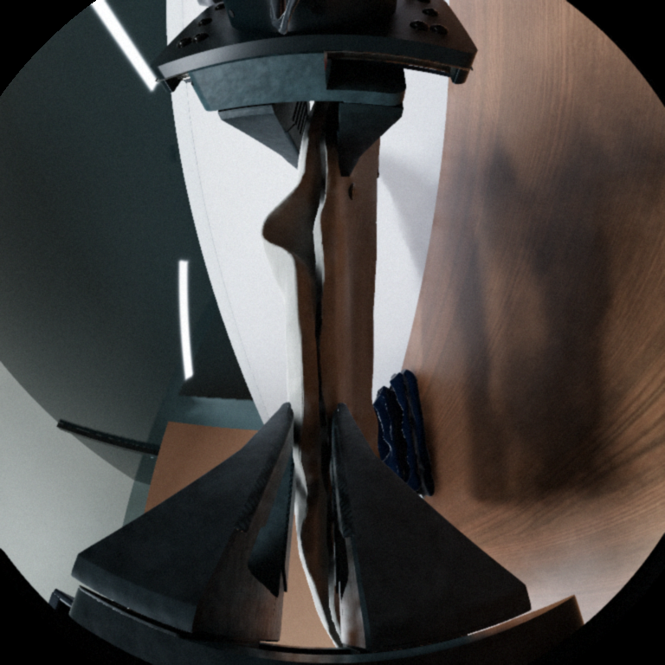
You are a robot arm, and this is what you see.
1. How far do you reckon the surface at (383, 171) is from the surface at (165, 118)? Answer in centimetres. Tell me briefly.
Estimated: 37.9 cm.
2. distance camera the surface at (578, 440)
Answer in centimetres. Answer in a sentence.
That's 12.1 cm.
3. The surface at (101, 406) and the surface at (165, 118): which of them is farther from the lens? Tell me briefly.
The surface at (101, 406), I'd say.
